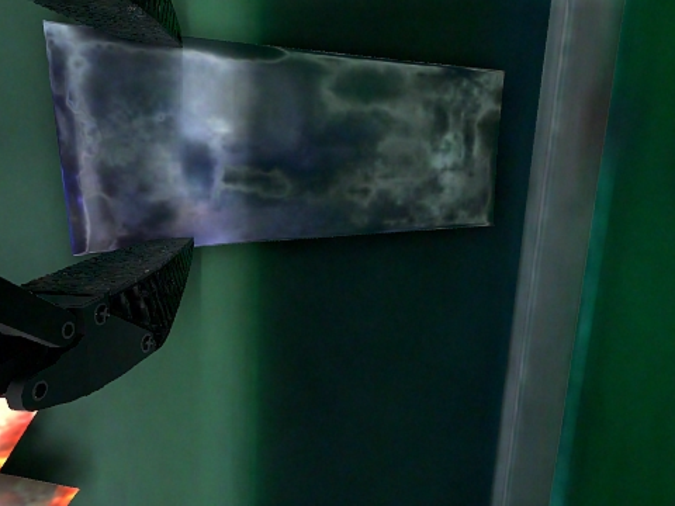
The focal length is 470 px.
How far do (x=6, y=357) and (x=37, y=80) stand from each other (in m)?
0.110

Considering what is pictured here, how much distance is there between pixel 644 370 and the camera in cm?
25.5

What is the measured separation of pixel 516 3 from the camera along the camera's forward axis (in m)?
0.232

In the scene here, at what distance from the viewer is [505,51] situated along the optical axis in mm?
235

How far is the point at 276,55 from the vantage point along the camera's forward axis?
189 mm

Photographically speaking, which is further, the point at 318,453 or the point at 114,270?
the point at 318,453

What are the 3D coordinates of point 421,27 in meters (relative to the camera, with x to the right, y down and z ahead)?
(0.040, -0.106, 0.216)

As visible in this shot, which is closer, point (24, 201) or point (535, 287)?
point (24, 201)

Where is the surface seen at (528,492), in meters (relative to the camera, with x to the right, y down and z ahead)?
(0.123, 0.155, 0.292)

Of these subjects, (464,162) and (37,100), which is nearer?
(37,100)

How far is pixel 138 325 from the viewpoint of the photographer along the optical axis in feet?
0.471

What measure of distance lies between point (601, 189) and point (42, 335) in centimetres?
29.1

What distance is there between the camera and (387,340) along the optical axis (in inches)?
9.62

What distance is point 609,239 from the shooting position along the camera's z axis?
0.274 metres

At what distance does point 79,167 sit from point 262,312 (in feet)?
0.301

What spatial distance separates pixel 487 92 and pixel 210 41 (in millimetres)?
131

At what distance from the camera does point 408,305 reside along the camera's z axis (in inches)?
9.63

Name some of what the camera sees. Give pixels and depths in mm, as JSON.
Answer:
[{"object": "thin marbled slab", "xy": [229, 138], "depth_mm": 189}]
